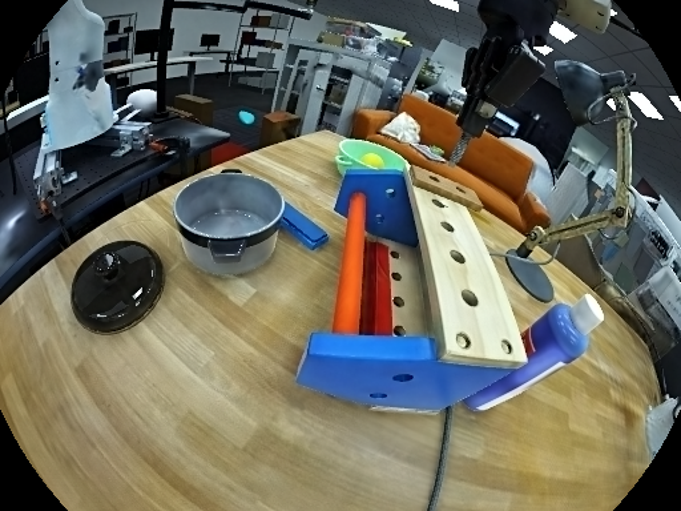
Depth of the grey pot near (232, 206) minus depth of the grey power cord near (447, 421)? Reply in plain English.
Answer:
Depth difference is 128mm.
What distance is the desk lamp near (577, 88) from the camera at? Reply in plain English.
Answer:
Maybe 264mm.
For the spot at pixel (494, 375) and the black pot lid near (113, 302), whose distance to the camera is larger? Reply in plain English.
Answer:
The more distant is the black pot lid near (113, 302).
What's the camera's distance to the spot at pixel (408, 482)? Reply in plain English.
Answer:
Its depth is about 153mm.
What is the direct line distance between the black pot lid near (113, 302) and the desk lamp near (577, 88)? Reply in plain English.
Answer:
Close to 768mm.
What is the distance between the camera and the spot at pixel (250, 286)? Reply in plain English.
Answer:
Approximately 259mm.
